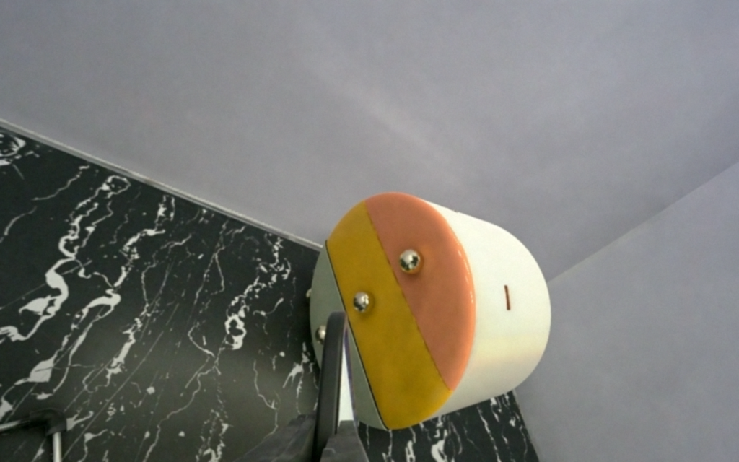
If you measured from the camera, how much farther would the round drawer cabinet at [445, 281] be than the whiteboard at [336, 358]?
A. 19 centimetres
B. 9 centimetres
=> A
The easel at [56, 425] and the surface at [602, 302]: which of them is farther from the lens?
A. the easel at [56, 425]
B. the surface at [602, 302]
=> B
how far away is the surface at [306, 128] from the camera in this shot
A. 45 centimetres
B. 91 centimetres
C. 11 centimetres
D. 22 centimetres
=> A
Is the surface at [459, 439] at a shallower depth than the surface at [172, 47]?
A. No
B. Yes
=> A
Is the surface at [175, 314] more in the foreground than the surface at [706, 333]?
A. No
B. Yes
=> B
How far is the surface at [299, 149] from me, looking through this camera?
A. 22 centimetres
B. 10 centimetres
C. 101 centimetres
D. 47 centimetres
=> D
